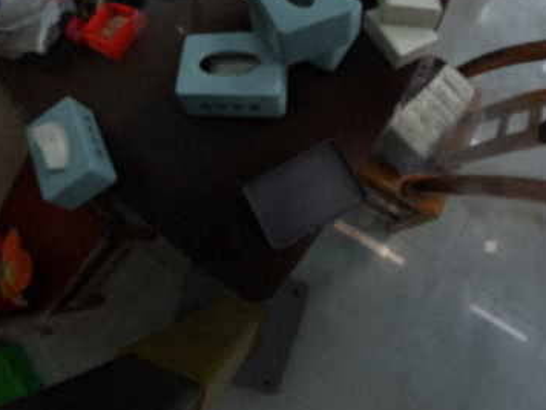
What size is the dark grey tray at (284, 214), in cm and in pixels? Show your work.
Real size ≈ 15.7 cm
Edges: (257, 219), (352, 168)
Size in pixels = sqrt((352 - 257)^2 + (219 - 168)^2) = 108 px
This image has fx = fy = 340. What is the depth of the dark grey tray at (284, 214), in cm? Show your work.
Depth = focal length * real size / size in pixels = 340 * 15.7 / 108 = 49.4 cm
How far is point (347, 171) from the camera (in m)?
0.480
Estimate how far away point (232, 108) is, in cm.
50.3
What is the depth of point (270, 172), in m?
0.492
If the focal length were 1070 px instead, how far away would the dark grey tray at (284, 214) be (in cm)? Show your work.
Depth = focal length * real size / size in pixels = 1070 * 15.7 / 108 = 155.5 cm
